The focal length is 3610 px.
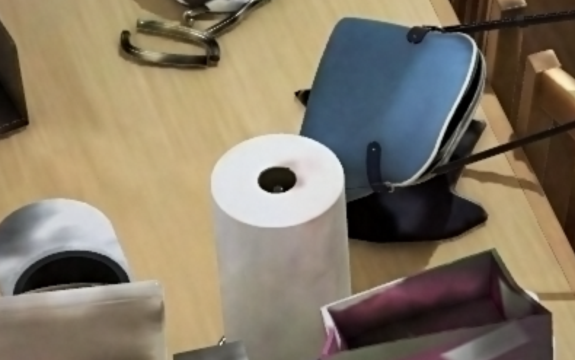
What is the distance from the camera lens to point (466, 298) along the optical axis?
12.147 ft

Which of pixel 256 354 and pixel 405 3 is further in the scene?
pixel 405 3

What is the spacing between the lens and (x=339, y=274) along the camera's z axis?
3.871 m

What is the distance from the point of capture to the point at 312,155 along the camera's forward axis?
3846 millimetres

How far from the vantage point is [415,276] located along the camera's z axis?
3669 mm

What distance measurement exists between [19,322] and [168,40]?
93.7cm

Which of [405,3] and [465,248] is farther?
[405,3]

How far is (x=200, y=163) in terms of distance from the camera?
4257 millimetres

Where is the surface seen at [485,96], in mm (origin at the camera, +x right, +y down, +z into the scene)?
(237, -99, 4311)

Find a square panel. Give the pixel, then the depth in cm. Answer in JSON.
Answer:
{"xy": [102, 328], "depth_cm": 357.2}

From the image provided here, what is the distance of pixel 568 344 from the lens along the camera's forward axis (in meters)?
4.026

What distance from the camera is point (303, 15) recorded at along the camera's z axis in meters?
4.428

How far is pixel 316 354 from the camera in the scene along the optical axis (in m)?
3.918

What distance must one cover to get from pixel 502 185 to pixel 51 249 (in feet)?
2.014

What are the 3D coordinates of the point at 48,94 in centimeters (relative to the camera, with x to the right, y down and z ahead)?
(-28.8, -10.4, 435.5)

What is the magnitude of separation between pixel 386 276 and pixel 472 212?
0.436 feet

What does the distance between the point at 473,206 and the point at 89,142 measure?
473 millimetres
